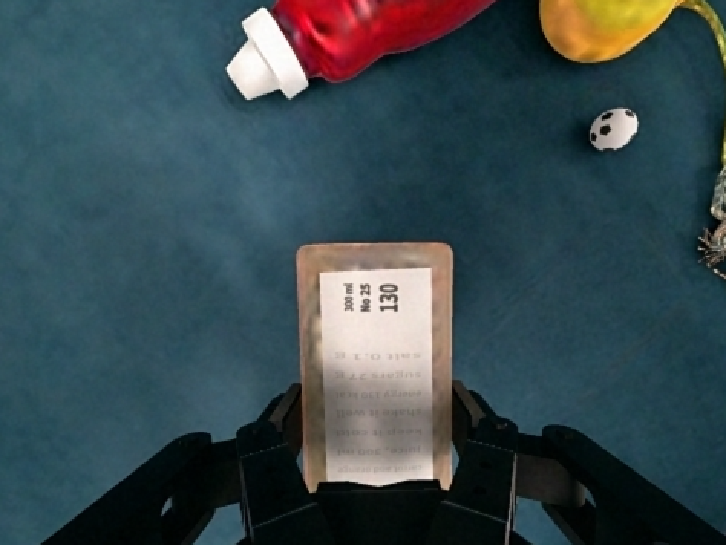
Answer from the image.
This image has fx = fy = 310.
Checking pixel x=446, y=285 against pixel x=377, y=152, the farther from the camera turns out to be pixel x=377, y=152.
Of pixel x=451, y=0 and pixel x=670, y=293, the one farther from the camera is pixel x=670, y=293.
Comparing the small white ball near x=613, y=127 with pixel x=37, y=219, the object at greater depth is pixel x=37, y=219.
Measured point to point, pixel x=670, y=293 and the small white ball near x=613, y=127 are 5 inches apart.
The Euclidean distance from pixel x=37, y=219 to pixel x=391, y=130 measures 9 inches.
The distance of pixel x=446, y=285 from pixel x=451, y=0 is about 6 inches.
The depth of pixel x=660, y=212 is 8 inches.
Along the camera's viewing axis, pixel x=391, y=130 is 8 inches out.
